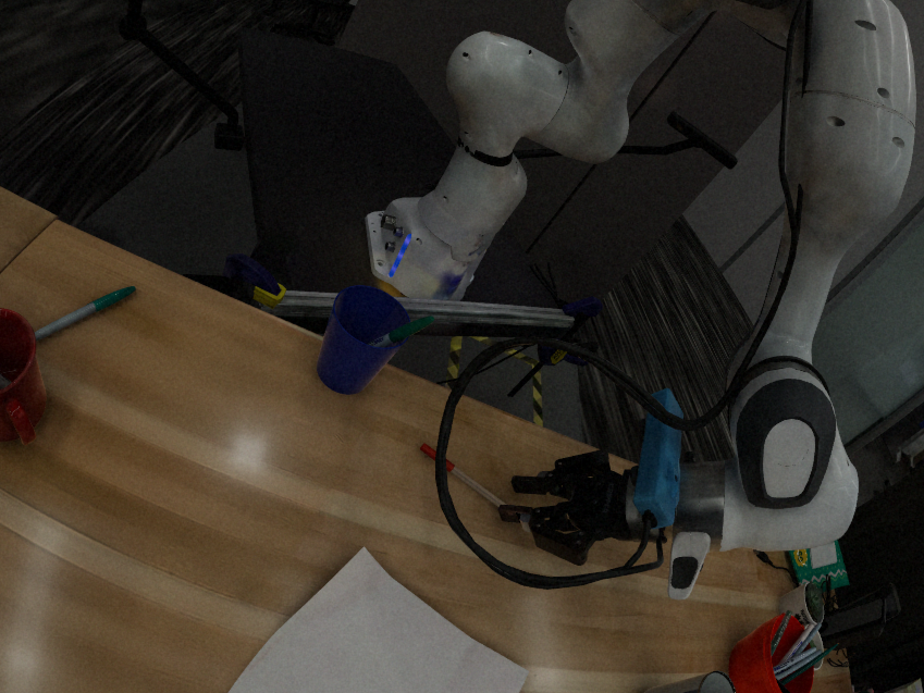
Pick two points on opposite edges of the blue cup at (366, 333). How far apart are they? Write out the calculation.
Real size ≈ 11.5 cm
Edge pixels: (349, 394), (380, 289)
Size in the image = √((380 − 349)² + (394 − 289)²) = 109 px
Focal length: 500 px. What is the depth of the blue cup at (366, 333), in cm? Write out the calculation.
Depth = focal length × real size ÷ size in the image = 500 × 11.5 ÷ 109 = 52.8 cm
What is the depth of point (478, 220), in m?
0.643
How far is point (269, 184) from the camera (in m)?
0.760
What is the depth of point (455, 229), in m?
0.656
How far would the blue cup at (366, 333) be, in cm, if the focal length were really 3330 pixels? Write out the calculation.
Depth = focal length × real size ÷ size in the image = 3330 × 11.5 ÷ 109 = 351.3 cm
